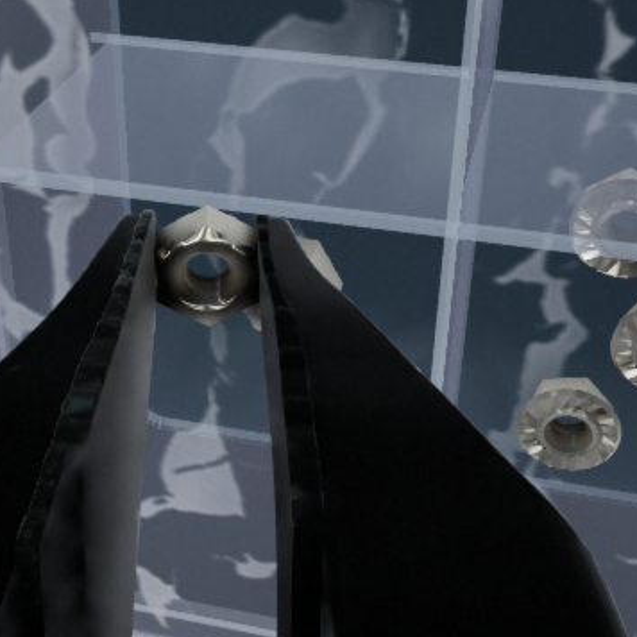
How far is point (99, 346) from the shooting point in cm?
11.5

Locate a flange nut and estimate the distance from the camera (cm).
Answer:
(541,430), 16.4 cm

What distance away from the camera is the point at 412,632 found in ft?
0.267

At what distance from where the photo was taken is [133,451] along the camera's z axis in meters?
0.133

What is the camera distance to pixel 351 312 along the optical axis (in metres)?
0.122

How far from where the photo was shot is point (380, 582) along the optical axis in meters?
0.086

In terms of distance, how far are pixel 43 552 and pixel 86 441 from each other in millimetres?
13

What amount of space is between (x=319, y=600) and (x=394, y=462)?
13 mm

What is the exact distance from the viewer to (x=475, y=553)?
8.9cm

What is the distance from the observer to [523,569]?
87 millimetres

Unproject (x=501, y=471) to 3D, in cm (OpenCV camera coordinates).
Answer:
(1.4, 1.2, 9.8)

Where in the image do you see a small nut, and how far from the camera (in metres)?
(170, 242), 0.142 metres

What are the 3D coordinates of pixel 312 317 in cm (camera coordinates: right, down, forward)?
(-0.1, 0.0, 12.0)

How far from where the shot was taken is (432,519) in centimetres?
9.2

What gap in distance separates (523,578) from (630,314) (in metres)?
0.072
